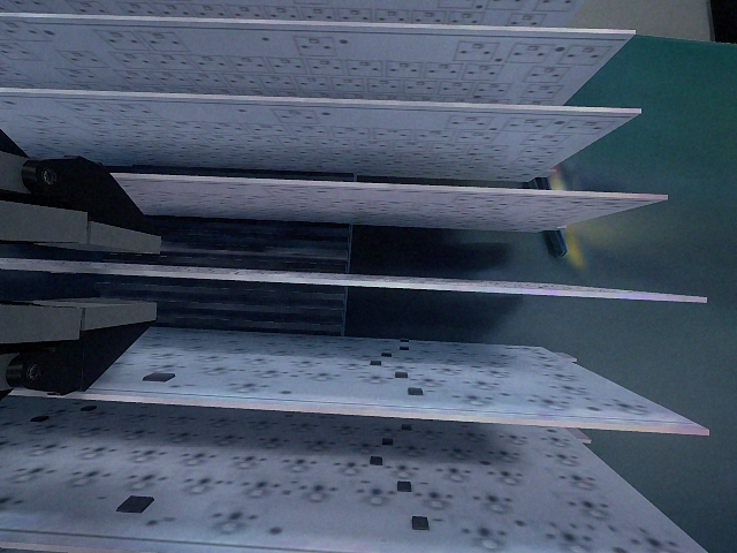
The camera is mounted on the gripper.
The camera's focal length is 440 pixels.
Identify whether the spot at (630, 433) is left or right of the gripper in the image.
right
To center the spot at (678, 482) on the gripper's axis, what sideways and vertical motion is required?
right: 24.7 centimeters and down: 10.7 centimeters
The gripper should point straight at the spot at (549, 307). How far must it move in each in-plane direction?
right: 19.3 centimeters and down: 1.6 centimeters
Approach-axis distance from fingertips to the spot at (630, 433), please.
10.2 centimeters
